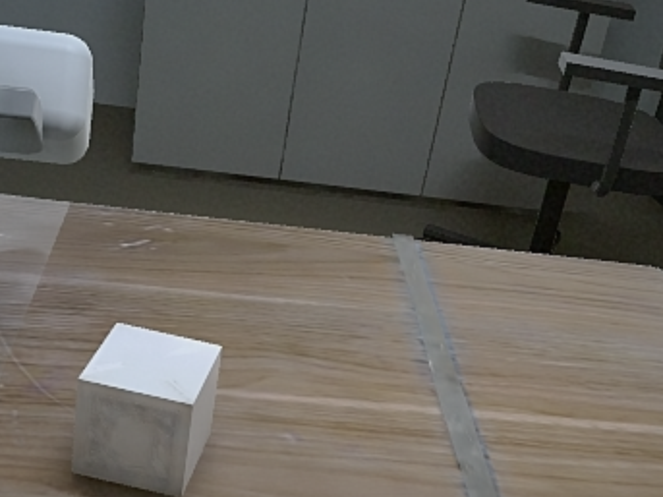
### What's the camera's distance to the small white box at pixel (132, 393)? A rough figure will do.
48 cm

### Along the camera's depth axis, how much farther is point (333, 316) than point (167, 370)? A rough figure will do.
18 cm

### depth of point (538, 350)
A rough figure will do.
68 cm

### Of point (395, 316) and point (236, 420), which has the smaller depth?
point (236, 420)

